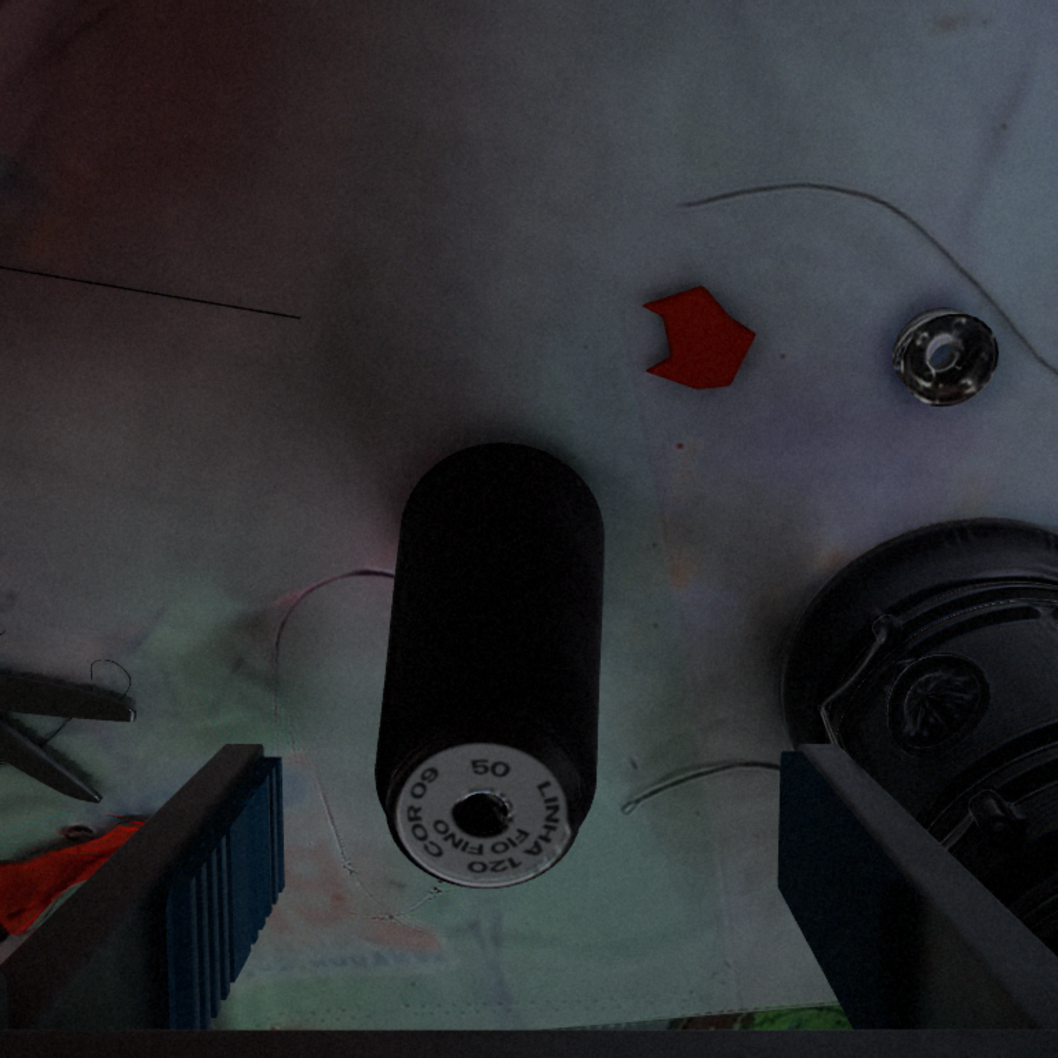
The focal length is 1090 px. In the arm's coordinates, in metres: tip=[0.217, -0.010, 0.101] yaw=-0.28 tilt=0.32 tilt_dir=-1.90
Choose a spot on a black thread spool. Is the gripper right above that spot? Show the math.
Black thread spool: pixel (515, 796)
Where the gripper would land: (532, 776)
Offset right in the picture ≈ -0.003 m
Offset up in the picture ≈ -0.005 m
Picture right, in the arm's axes = (cos(yaw), sin(yaw)) = (cos(-0.28), sin(-0.28)) = (0.961, -0.276)
Picture up, in the arm's axes = (-sin(yaw), cos(yaw)) = (0.276, 0.961)
Move = offset right · picture right + offset up · picture up = -0.003 · (0.961, -0.276) + (-0.005) · (0.276, 0.961) = (-0.004, -0.004) m
Target = tip + move = (0.217, -0.010) + (-0.004, -0.004) = (0.213, -0.014) m
Distance to move = √((-0.004)² + (-0.004)²) = 0.006 m
Lined up (within 0.02 m)? 0.006 < 0.02, so yes
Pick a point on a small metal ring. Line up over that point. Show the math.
Small metal ring: pixel (963, 375)
Where the gripper would land: (532, 776)
Offset right in the picture ≈ 0.099 m
Offset up in the picture ≈ 0.035 m
Picture right, in the arm's axes = (cos(yaw), sin(yaw)) = (cos(-0.28), sin(-0.28)) = (0.961, -0.276)
Picture up, in the arm's axes = (-sin(yaw), cos(yaw)) = (0.276, 0.961)
Move = offset right · picture right + offset up · picture up = 0.099 · (0.961, -0.276) + 0.035 · (0.276, 0.961) = (0.105, 0.006) m
Target = tip + move = (0.217, -0.010) + (0.105, 0.006) = (0.322, -0.004) m
Distance to move = √(0.105² + 0.006²) = 0.105 m
Lined up to begin with (within 0.02 m)? 0.105 ≥ 0.02, so no
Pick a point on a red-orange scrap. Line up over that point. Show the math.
Red-orange scrap: pixel (697, 328)
Where the gripper would land: (532, 776)
Offset right in the picture ≈ 0.037 m
Offset up in the picture ≈ 0.045 m
Picture right, in the arm's axes = (cos(yaw), sin(yaw)) = (cos(-0.28), sin(-0.28)) = (0.961, -0.276)
Picture up, in the arm's axes = (-sin(yaw), cos(yaw)) = (0.276, 0.961)
Move = offset right · picture right + offset up · picture up = 0.037 · (0.961, -0.276) + 0.045 · (0.276, 0.961) = (0.048, 0.033) m
Target = tip + move = (0.217, -0.010) + (0.048, 0.033) = (0.265, 0.023) m
Distance to move = √(0.048² + 0.033²) = 0.058 m
Lined up to begin with (within 0.02 m)? 0.058 ≥ 0.02, so no
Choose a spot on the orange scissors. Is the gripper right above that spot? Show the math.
Orange scissors: pixel (36, 699)
Where the gripper would land: (532, 776)
Offset right in the picture ≈ -0.138 m
Offset up in the picture ≈ -0.057 m (as if seen from straight overhead; perspective puts the point's pixel above the landing spot)
Picture right, in the arm's axes = (cos(yaw), sin(yaw)) = (cos(-0.28), sin(-0.28)) = (0.961, -0.276)
Picture up, in the arm's axes = (-sin(yaw), cos(yaw)) = (0.276, 0.961)
Move = offset right · picture right + offset up · picture up = -0.138 · (0.961, -0.276) + (-0.057) · (0.276, 0.961) = (-0.148, -0.017) m
Target = tip + move = (0.217, -0.010) + (-0.148, -0.017) = (0.069, -0.027) m
Distance to move = √((-0.148)² + (-0.017)²) = 0.149 m
Lined up (within 0.02 m)? 0.149 ≥ 0.02, so no
